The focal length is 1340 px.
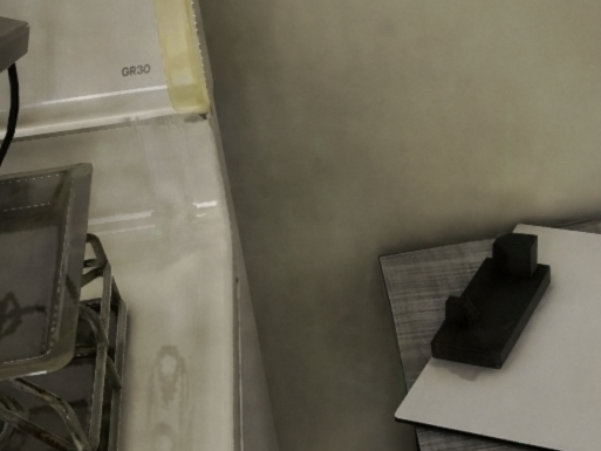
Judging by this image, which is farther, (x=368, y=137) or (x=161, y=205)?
(x=368, y=137)

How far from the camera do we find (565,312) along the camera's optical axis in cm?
112.4

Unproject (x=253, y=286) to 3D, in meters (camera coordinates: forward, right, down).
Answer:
(1.281, -0.045, 0.058)

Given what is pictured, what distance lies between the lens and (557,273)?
1.177 m

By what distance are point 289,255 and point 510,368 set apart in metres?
0.281

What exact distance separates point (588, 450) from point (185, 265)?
0.324m

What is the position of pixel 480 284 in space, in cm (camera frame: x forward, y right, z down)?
(114.7, 15.6, 5.1)

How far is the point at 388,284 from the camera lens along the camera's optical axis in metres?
1.210

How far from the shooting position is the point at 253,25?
1.151 m

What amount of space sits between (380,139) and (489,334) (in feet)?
0.740

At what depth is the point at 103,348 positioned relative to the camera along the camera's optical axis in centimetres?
82.1

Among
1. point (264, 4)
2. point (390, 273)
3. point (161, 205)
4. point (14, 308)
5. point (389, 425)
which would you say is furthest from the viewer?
point (389, 425)

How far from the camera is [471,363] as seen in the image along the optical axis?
1077mm

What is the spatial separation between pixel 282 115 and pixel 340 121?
0.170 feet

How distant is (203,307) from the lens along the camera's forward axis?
0.901 m

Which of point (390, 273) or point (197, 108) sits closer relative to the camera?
point (197, 108)

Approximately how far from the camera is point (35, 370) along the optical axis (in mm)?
701
